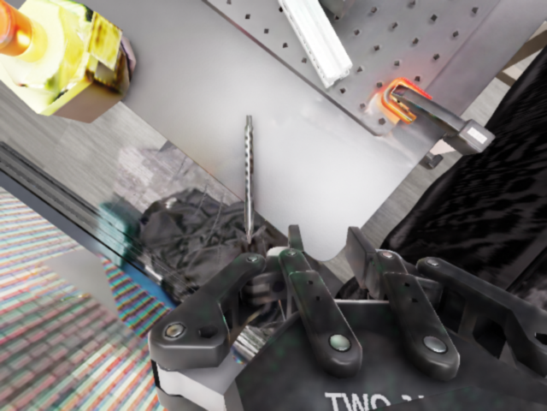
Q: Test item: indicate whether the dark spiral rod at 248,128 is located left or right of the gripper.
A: To bring the tool in line with the dark spiral rod at 248,128, nudge it left.
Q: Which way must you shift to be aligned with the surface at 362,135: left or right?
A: Relative to my fingers, the surface at 362,135 is on my right.
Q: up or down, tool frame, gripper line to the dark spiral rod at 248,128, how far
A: According to the wrist camera, the dark spiral rod at 248,128 sits relative to the claw's center line at 67 mm up.
